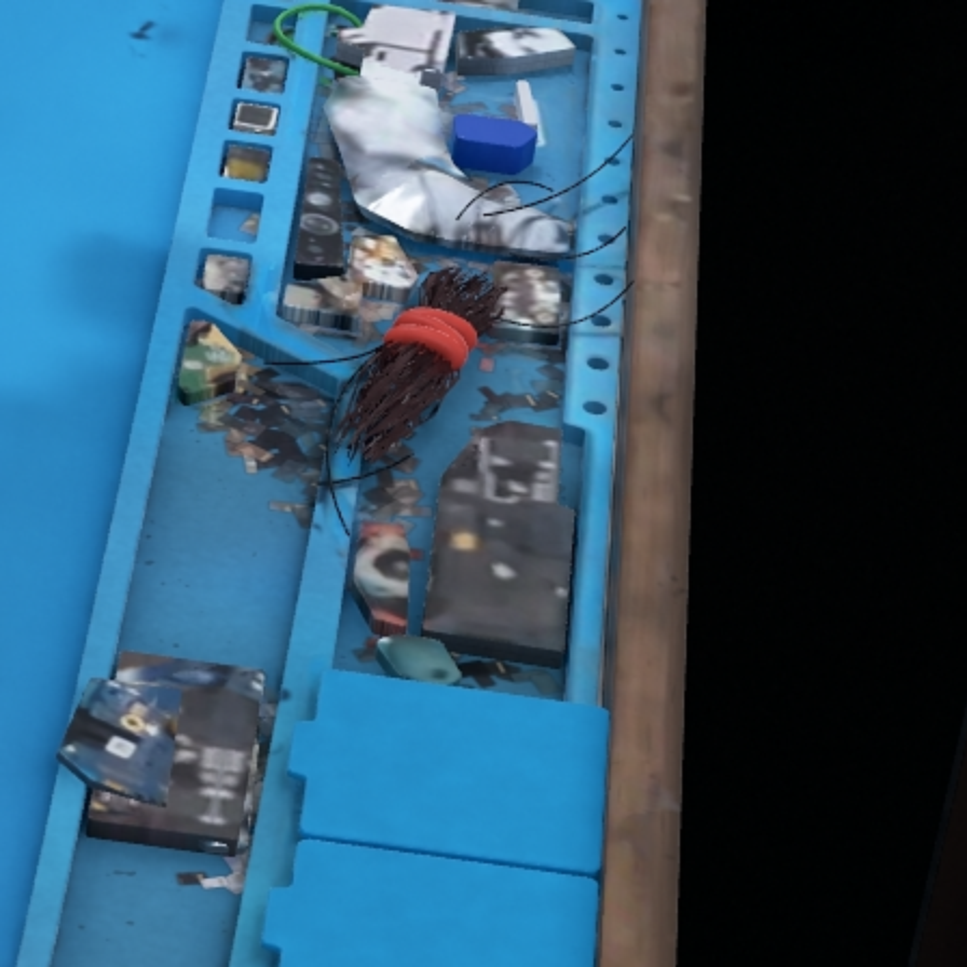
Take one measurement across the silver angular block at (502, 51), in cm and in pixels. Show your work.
Physical size: about 2.7 cm
Edge pixels: (455, 51), (573, 51)
Size in the image = 573 - 455 = 118 px
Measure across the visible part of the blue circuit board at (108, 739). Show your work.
Physical size: about 1.9 cm
Edge pixels: (65, 733), (174, 748)
Size in the image = sqrt((174 - 65)^2 + (748 - 733)^2) = 110 px
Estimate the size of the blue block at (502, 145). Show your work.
Physical size: about 1.8 cm
Edge pixels: (451, 138), (535, 150)
Size in the image = sqrt((535 - 451)^2 + (150 - 138)^2) = 85 px
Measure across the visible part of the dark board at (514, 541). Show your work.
Physical size: about 2.6 cm
Edge pixels: (434, 532), (571, 549)
Size in the image = sqrt((571 - 434)^2 + (549 - 532)^2) = 138 px
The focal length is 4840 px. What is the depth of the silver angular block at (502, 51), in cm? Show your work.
Depth = focal length * physical size / size in the image = 4840 * 2.7 / 118 = 110.7 cm
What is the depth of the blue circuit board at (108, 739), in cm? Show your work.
Depth = focal length * physical size / size in the image = 4840 * 1.9 / 110 = 83.6 cm
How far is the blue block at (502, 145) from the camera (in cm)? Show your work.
Depth = focal length * physical size / size in the image = 4840 * 1.8 / 85 = 102.5 cm
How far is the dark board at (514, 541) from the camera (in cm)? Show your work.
Depth = focal length * physical size / size in the image = 4840 * 2.6 / 138 = 91.2 cm
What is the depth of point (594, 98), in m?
1.042
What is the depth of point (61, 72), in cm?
102.4
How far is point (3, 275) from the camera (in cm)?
95.6
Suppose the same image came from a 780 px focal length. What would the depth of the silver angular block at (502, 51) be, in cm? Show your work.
Depth = focal length * physical size / size in the image = 780 * 2.7 / 118 = 17.8 cm
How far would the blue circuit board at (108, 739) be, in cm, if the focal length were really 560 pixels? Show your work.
Depth = focal length * physical size / size in the image = 560 * 1.9 / 110 = 9.7 cm
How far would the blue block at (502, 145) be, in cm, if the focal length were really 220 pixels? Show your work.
Depth = focal length * physical size / size in the image = 220 * 1.8 / 85 = 4.7 cm
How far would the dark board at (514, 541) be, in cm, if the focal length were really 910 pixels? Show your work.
Depth = focal length * physical size / size in the image = 910 * 2.6 / 138 = 17.1 cm
